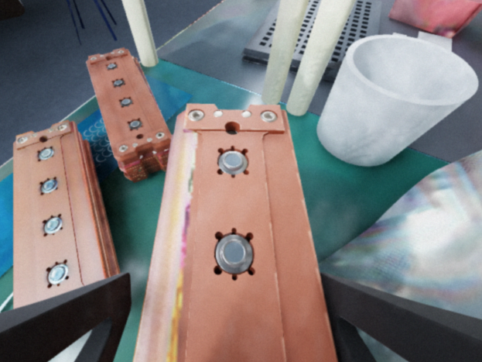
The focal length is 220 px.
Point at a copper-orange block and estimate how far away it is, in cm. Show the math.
Position in the image: (127, 122)
Edge pixels: (101, 112), (151, 95)
Span in the image = sqrt((151 - 101)^2 + (112 - 95)^2) = 53 px
Actual span ≈ 5.9 cm
Depth = focal length * actual span / span in the image = 220 * 5.9 / 53 = 24.5 cm
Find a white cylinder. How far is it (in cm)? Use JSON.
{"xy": [381, 78], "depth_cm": 27.1}
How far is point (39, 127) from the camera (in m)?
1.33
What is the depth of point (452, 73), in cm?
21.8
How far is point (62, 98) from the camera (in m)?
1.47
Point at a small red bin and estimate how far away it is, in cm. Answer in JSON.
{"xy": [429, 6], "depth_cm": 41.4}
